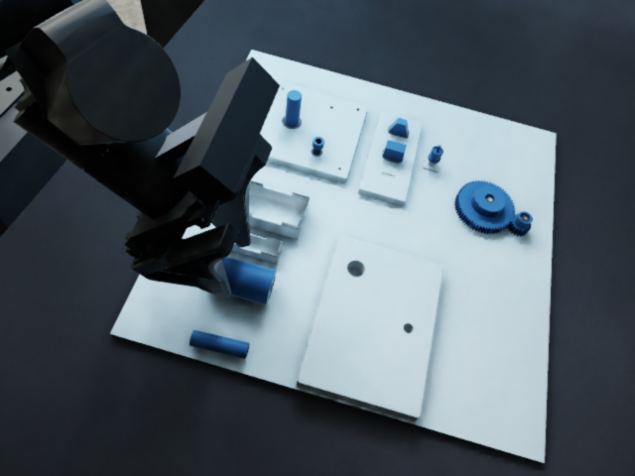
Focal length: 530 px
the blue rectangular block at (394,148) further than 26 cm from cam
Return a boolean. true
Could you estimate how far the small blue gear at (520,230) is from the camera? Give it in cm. 55.1 cm
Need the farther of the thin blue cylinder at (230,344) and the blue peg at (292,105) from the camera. the blue peg
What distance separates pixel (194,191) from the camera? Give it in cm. 29.9 cm
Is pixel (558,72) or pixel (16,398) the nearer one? pixel (16,398)
